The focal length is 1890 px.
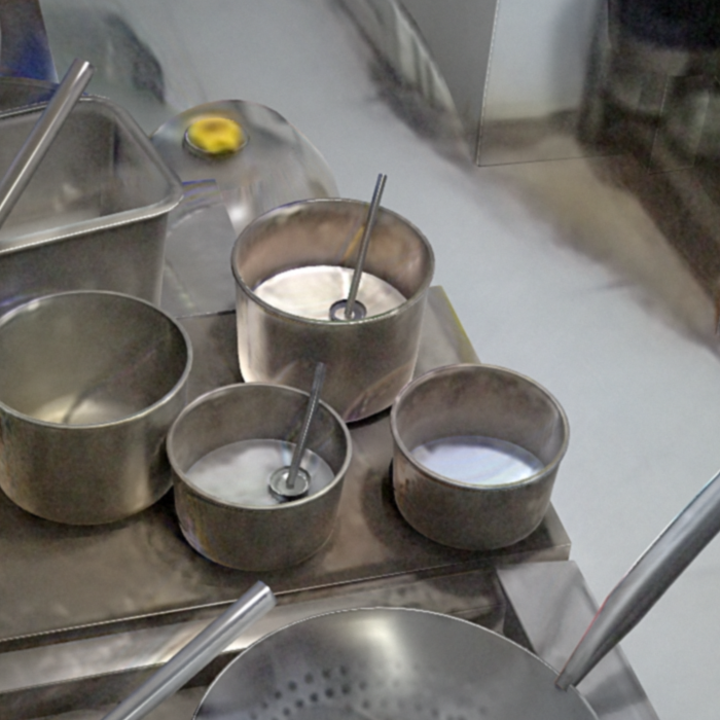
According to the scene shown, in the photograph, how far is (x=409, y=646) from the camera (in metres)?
1.316

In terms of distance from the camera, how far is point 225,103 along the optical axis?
84.17 inches

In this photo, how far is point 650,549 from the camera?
51.38 inches

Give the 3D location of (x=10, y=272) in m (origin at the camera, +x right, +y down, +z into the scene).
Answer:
(-0.269, -0.068, 1.453)

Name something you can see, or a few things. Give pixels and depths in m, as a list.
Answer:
- metal utensil [284, 479]: 1.420 m
- steel container [62, 375]: 1.492 m

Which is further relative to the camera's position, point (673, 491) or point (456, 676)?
point (673, 491)

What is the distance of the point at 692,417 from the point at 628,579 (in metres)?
1.464

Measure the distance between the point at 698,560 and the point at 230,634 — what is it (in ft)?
4.484

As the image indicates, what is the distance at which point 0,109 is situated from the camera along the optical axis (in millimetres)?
2229

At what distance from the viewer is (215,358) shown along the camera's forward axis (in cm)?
157.5

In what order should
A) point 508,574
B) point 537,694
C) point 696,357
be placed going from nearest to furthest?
point 537,694 < point 508,574 < point 696,357

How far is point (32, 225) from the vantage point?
1631 millimetres

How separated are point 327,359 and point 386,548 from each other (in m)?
0.154

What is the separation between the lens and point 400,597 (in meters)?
1.391

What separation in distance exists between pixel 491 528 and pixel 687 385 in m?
1.445

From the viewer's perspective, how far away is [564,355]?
2.818 m

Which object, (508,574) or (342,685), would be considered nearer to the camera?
(342,685)

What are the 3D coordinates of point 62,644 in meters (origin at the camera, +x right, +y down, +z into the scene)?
(-0.211, 0.201, 1.335)
